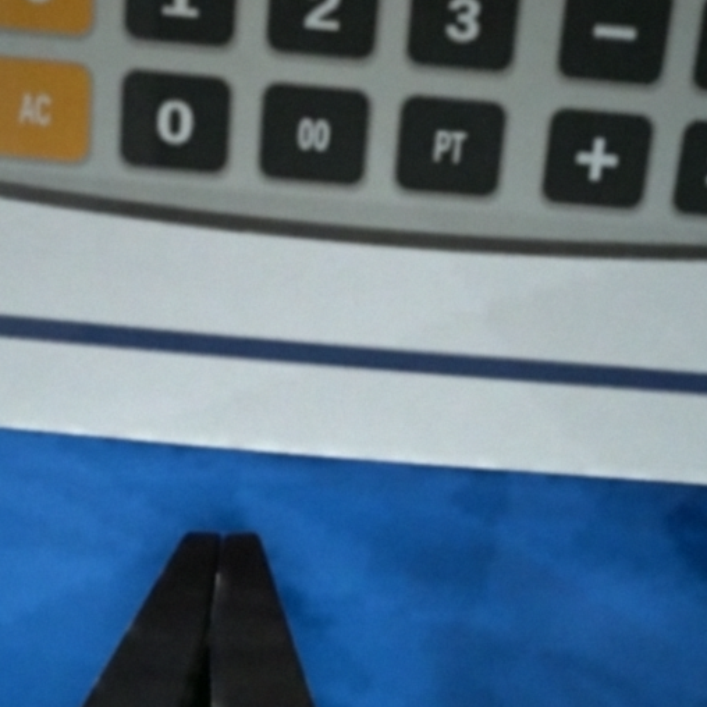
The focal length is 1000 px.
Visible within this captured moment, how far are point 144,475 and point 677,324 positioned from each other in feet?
0.254

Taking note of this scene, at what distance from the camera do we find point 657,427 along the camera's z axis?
100 mm

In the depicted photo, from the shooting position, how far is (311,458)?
141 millimetres

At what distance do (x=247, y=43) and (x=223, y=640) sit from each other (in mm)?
57

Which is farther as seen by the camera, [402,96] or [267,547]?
[267,547]

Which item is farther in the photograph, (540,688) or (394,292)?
(540,688)

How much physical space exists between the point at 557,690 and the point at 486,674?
0.037 ft

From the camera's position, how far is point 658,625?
14.9 centimetres

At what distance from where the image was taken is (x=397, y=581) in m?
0.146

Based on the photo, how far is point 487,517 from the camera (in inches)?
5.67

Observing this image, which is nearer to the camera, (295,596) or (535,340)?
(535,340)

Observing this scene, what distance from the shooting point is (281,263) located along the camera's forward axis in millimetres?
95

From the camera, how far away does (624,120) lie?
3.66 inches

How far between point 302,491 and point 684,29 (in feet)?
0.262

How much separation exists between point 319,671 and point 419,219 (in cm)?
8.2

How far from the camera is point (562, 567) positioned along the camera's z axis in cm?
14.6

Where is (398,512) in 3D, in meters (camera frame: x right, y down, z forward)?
(0.007, 0.023, 0.143)

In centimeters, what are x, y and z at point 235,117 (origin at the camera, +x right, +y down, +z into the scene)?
(-1.1, -2.2, 9.2)

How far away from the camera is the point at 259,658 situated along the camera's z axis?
0.095 meters

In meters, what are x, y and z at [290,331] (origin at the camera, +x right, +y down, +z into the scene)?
(-0.006, -0.002, 0.097)

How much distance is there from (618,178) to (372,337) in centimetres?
2.8
